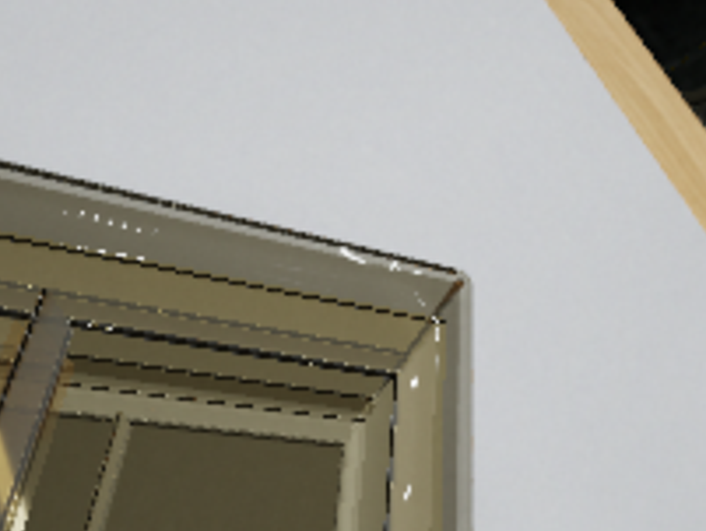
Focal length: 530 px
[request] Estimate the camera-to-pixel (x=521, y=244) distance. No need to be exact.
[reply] 0.23 m
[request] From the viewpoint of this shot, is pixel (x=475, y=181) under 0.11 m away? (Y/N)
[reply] N
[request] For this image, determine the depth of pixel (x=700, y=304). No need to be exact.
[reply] 0.24 m
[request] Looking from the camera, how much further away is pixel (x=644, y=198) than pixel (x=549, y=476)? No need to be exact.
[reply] 0.09 m
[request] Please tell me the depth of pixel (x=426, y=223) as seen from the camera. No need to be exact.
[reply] 0.23 m
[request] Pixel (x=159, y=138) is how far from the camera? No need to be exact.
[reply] 0.22 m
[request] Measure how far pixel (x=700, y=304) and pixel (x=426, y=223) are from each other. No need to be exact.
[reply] 0.14 m
